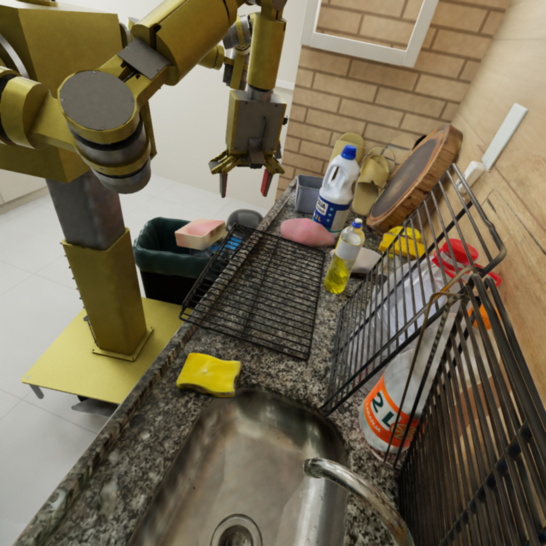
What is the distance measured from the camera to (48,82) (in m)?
0.561

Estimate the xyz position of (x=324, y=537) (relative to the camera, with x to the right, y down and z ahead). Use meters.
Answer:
(0.085, 0.437, 0.505)

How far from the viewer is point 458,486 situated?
0.256 meters

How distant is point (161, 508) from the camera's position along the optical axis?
48.9cm

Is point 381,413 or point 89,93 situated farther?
point 381,413

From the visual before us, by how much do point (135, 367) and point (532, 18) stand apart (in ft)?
5.021

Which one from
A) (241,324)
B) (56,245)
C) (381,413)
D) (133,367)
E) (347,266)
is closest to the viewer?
(381,413)

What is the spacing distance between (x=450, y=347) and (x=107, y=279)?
0.940m

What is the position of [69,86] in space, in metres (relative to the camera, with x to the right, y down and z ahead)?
(-0.207, -0.190, 0.311)

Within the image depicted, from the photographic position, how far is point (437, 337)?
31.7 cm

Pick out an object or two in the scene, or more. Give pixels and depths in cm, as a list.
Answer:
- chrome faucet [316, 471]: 32.0 cm
- white bleach bottle [327, 208]: 97.9 cm
- black wire rack [373, 372]: 45.0 cm
- yellow dish soap bottle [347, 256]: 75.4 cm
- olive slipper [368, 194]: 119.7 cm

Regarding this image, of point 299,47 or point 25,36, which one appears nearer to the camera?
point 25,36

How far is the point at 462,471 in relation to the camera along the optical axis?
24.7 cm

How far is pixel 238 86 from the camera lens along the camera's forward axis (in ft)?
3.616

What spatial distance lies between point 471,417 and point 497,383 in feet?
0.134

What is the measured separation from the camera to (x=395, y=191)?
1014mm

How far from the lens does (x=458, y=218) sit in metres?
0.426

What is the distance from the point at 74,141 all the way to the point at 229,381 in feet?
1.452
